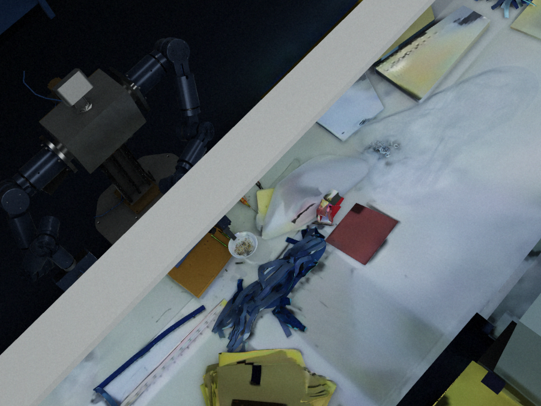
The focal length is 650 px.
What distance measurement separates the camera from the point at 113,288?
1.452 meters

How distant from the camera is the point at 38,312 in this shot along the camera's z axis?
3.482 m

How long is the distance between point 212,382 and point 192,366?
0.414 ft

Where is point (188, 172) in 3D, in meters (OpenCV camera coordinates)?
(-0.197, -0.072, 1.556)

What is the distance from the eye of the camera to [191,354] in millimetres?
2400

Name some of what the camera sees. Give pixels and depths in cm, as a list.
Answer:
- dark blue strap (189, 316): 246.7 cm

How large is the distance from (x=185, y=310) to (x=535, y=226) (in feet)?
4.428

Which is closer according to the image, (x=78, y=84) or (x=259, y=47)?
(x=78, y=84)

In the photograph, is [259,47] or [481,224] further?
[259,47]

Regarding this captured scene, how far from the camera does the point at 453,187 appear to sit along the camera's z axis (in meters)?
2.511

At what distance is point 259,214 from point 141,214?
817 millimetres

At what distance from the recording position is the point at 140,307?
252.6 centimetres

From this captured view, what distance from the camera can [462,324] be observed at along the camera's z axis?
226.5cm

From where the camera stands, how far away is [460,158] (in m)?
2.563

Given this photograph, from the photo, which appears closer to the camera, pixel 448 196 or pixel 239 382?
pixel 239 382

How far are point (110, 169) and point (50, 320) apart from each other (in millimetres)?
1573

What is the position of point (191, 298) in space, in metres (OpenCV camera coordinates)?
(-0.305, 0.369, 2.502)

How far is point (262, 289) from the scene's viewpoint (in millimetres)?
2434
